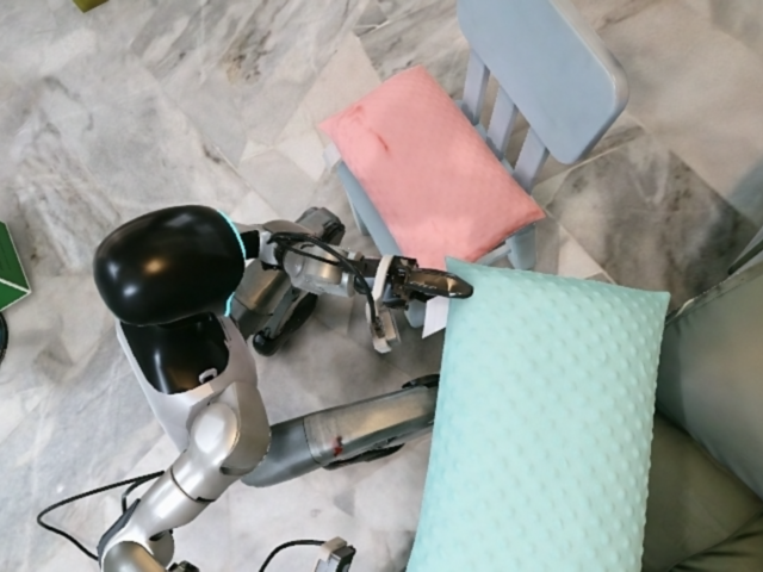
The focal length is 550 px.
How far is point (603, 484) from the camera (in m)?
0.540
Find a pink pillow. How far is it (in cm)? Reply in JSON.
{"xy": [428, 155], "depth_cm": 100.3}
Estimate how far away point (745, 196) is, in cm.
124.4
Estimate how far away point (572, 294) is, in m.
0.599
